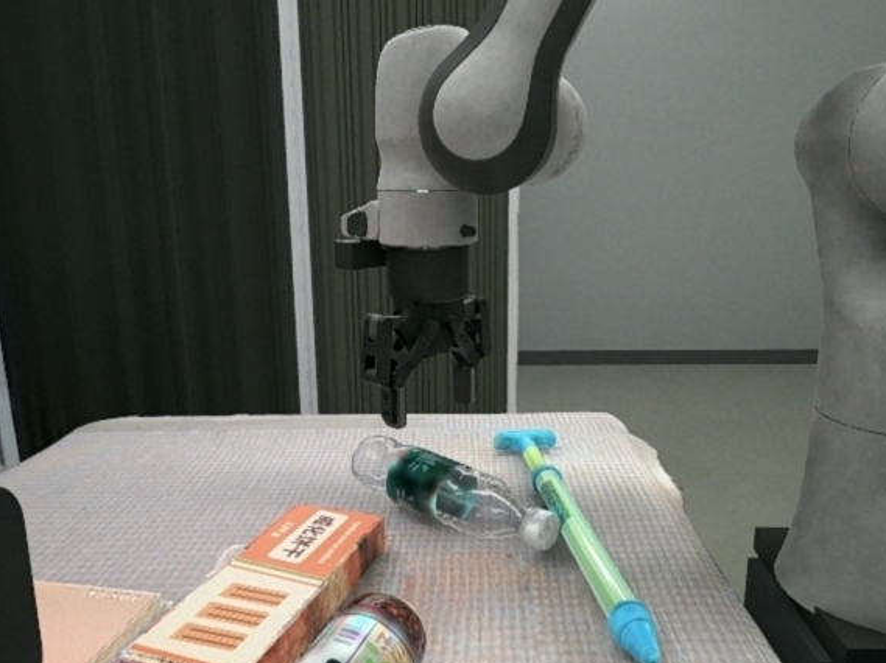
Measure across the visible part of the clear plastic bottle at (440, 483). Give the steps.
Real span ≈ 5.7 cm
Edge pixels: (427, 516), (450, 459)
Span in the image = √((450 - 427)² + (516 - 459)²) = 61 px
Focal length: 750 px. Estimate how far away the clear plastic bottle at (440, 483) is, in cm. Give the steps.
Distance from the camera = focal length · real span / span in the image = 750 · 5.7 / 61 = 70.1 cm
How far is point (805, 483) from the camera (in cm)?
56.5
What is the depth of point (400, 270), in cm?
64.8
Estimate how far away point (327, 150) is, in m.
1.521
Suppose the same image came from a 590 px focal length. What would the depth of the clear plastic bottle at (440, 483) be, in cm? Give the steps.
Distance from the camera = focal length · real span / span in the image = 590 · 5.7 / 61 = 55.1 cm
